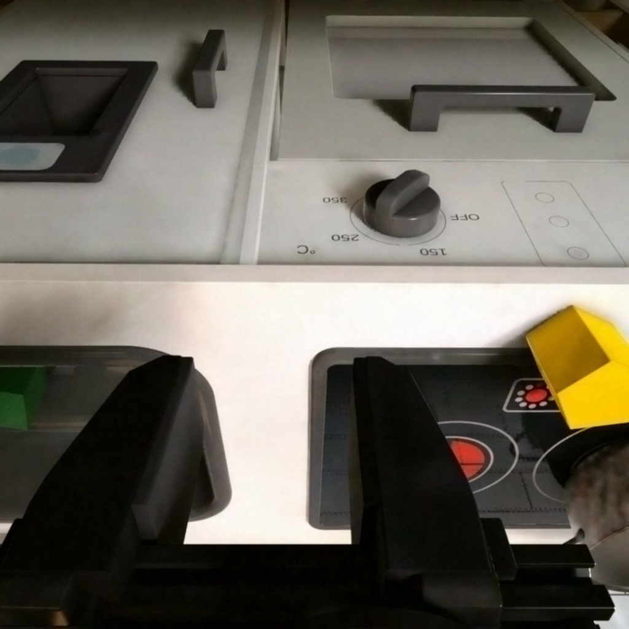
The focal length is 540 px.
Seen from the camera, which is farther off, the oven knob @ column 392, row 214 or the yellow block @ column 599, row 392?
oven knob
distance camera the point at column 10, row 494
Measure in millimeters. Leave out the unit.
381
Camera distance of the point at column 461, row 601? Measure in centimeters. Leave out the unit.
6.6
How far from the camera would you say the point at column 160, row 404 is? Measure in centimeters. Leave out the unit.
9.4
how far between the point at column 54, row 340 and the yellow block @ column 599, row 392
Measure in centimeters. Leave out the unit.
24.5
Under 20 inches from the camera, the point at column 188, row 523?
Yes.
